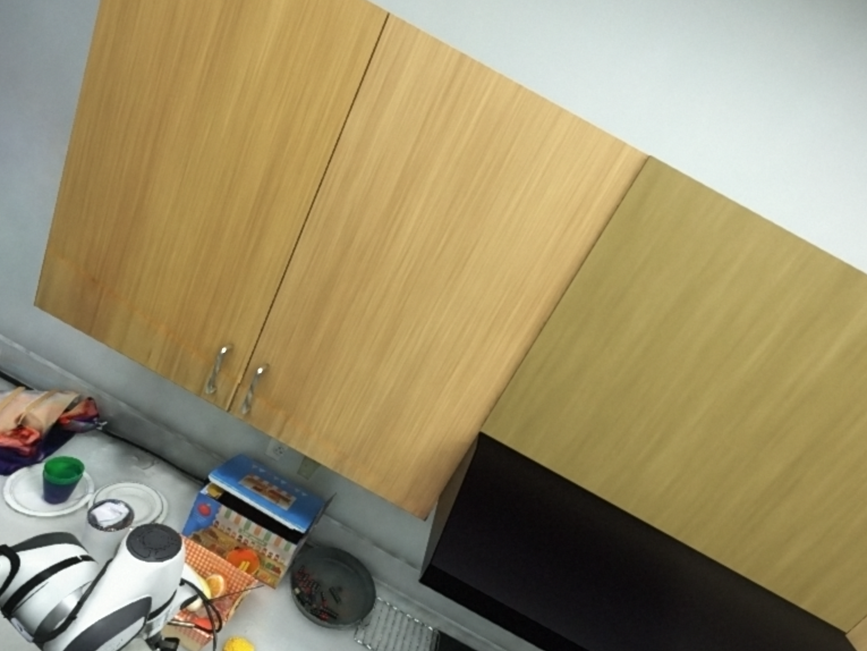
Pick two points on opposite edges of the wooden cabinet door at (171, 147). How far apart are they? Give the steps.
Physical span ≈ 45.4 cm
Opposite edges: (76, 109), (312, 205)
Span in pixels = √((312 - 76)² + (205 - 109)²) = 255 px
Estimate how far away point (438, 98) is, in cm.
78.3
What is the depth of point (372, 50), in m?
0.778
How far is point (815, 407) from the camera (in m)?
0.817
